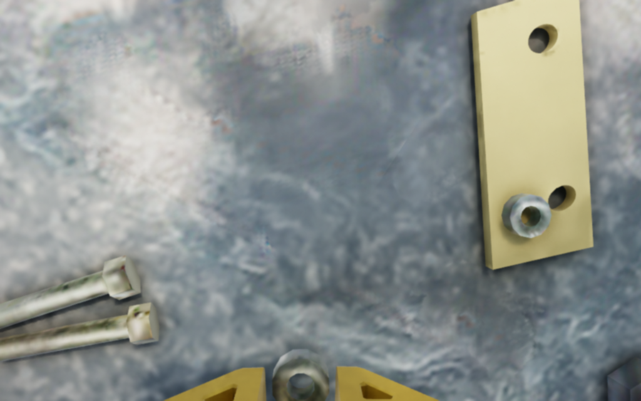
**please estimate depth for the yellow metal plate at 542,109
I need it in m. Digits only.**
0.121

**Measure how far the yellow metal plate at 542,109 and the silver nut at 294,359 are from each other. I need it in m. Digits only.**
0.086

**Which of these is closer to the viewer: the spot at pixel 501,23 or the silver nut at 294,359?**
silver nut at 294,359

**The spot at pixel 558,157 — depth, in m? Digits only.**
0.123

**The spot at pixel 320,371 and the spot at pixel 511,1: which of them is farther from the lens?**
spot at pixel 511,1

